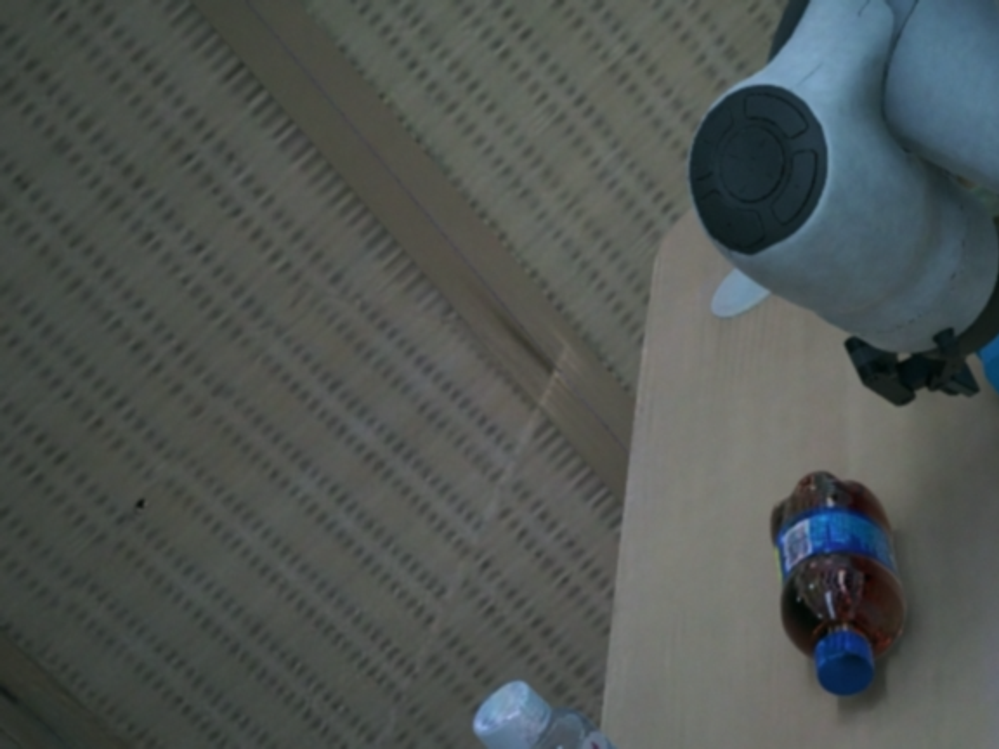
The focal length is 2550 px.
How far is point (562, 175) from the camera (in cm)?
212.7
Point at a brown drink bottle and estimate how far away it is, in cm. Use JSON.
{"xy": [845, 578], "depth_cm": 131.4}
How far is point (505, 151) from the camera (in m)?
2.11
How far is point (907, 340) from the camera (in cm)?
119.3
